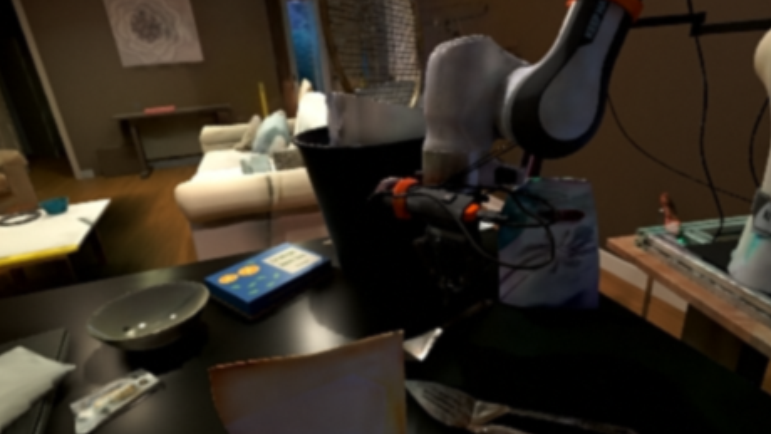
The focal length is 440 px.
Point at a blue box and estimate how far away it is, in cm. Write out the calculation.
Pixel: (257, 297)
Opposite edges: (220, 303), (325, 256)
Size in pixels = √((325 - 220)² + (303 - 256)²) = 115 px
Physical size ≈ 20.7 cm
Depth = focal length · physical size / size in pixels = 440 · 20.7 / 115 = 79.2 cm
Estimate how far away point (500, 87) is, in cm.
52.7
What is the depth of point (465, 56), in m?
0.496
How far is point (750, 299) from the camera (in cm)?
66.6
